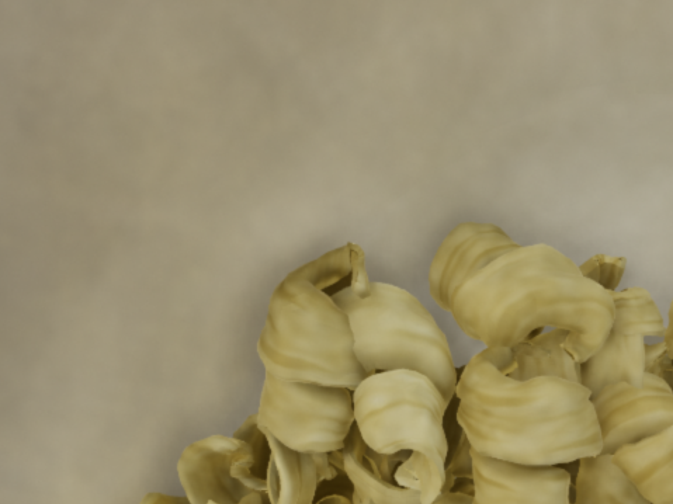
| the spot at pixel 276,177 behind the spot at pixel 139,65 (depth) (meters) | 0.023 |
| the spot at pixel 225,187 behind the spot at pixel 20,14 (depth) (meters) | 0.031 |
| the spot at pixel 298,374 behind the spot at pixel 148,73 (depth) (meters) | 0.023 |
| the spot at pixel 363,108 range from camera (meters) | 0.083 |
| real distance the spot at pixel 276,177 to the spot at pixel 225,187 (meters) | 0.008 |
